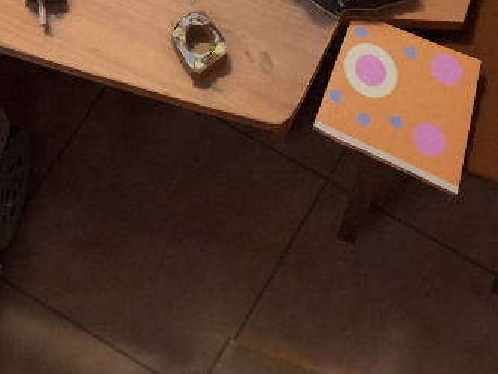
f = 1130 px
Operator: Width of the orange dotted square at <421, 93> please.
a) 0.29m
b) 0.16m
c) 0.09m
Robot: b)
